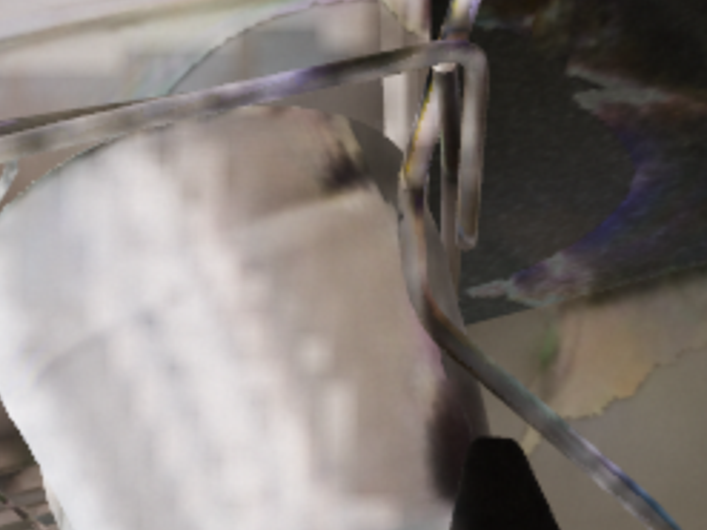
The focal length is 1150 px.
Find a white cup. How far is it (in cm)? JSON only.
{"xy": [230, 499], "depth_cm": 23.2}
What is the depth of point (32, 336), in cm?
24.9
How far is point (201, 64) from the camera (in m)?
0.31
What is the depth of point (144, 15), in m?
0.29
